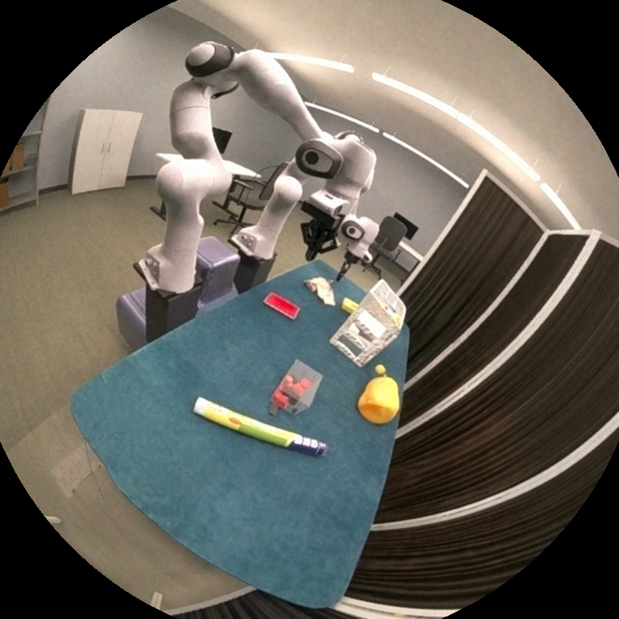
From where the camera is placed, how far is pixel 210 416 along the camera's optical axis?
1.347 feet

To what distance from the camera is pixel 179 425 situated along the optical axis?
381mm

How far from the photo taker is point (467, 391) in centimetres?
77.0

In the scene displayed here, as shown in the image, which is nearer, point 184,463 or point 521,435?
point 184,463

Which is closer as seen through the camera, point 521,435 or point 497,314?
point 521,435

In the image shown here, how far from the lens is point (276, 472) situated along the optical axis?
1.323 ft

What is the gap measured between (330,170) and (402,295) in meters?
1.01

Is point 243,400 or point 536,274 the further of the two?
point 536,274

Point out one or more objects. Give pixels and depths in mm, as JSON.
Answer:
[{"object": "clear box", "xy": [291, 388], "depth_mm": 508}, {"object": "organizer", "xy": [363, 341], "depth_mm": 782}, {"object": "yellow plush toy", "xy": [386, 396], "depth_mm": 614}, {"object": "towel", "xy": [318, 284], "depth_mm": 1057}]

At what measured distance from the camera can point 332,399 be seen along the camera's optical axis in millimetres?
634

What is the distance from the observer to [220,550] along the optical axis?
0.735 ft

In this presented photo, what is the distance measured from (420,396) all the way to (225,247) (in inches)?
49.90

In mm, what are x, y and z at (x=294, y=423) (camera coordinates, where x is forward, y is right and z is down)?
(520, -37, 279)

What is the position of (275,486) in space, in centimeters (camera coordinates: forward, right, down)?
(37.7, -7.1, 36.4)

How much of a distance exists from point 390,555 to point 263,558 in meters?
0.43

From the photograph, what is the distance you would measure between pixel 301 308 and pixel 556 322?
3.262 ft

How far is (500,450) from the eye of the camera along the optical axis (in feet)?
1.56

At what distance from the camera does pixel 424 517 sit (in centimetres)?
54.1
